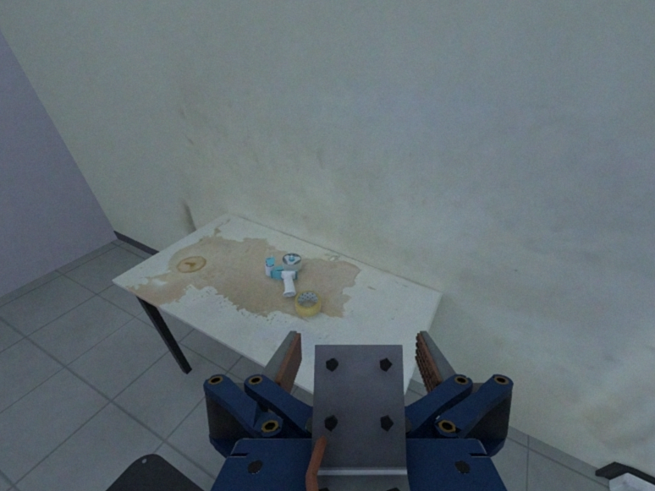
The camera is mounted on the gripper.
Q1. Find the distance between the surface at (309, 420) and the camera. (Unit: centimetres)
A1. 10.4 cm

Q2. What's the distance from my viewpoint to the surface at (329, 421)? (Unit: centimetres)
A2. 7.9 cm

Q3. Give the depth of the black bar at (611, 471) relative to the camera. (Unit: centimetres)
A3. 111.0 cm

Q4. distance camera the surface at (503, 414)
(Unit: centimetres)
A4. 11.7 cm

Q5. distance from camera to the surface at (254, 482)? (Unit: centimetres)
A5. 7.8 cm

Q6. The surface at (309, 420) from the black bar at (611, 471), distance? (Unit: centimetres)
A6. 194.1 cm

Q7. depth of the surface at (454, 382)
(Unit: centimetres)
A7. 12.2 cm

